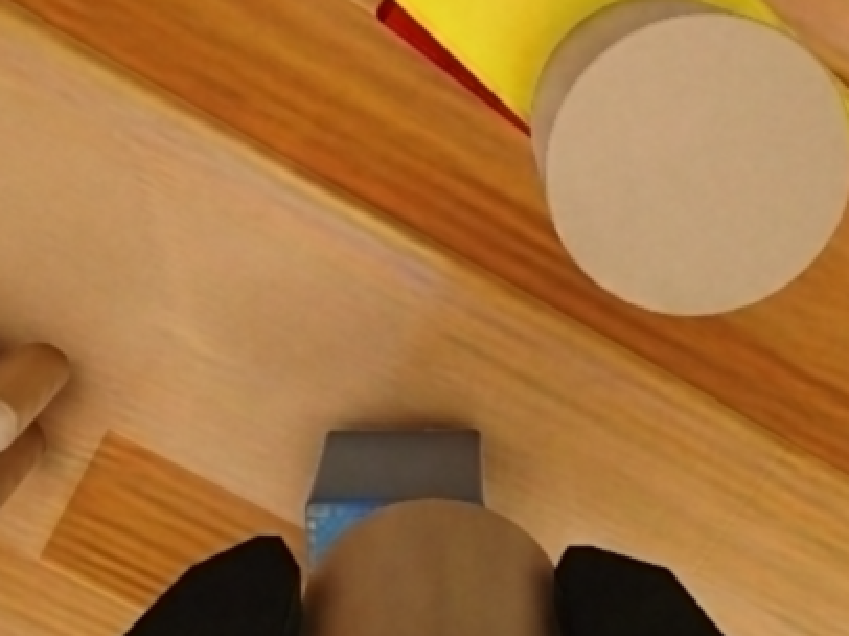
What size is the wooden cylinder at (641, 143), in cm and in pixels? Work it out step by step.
Actual span ≈ 3.3 cm
Edge pixels: (531, 107), (842, 211)
Apparent span = √((842 - 531)² + (211 - 107)²) = 328 px
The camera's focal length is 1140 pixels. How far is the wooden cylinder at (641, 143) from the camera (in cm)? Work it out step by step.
Distance = focal length × actual span / apparent span = 1140 × 3.3 / 328 = 11.5 cm
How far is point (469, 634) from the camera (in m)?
0.098
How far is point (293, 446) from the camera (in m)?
0.210
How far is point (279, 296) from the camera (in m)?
0.201
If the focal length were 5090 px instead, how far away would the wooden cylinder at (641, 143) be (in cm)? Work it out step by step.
Distance = focal length × actual span / apparent span = 5090 × 3.3 / 328 = 51.2 cm
